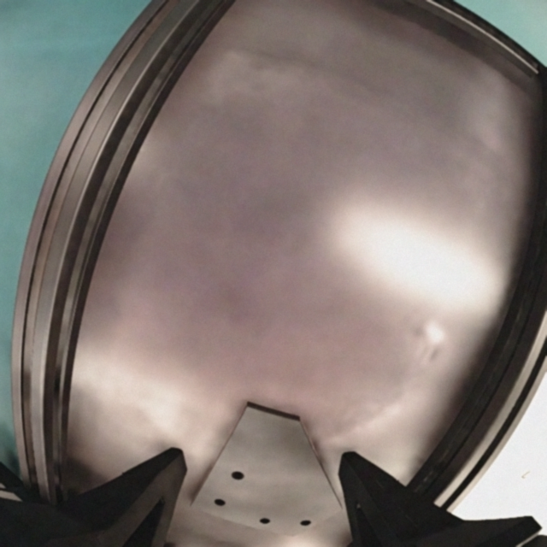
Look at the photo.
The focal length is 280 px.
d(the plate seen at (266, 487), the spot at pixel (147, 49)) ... 15.7 cm
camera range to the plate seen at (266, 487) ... 8.7 cm
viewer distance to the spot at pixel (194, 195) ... 8.3 cm
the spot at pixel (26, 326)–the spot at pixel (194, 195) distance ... 7.5 cm
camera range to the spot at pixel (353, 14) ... 7.6 cm
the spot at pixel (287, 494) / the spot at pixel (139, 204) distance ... 12.1 cm
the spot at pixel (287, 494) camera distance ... 8.8 cm
